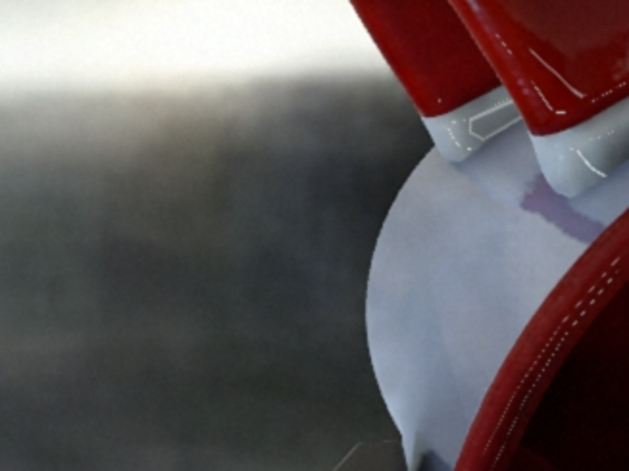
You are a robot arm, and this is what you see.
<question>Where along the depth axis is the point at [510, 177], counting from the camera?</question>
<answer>That's 13.4cm.</answer>
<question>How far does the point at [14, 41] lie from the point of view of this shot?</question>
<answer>I'd say 26.6cm.</answer>
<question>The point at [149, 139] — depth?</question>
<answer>Approximately 27.0cm.</answer>
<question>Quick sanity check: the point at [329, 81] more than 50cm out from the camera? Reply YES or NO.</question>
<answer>NO</answer>
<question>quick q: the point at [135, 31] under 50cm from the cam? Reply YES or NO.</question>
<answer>YES</answer>
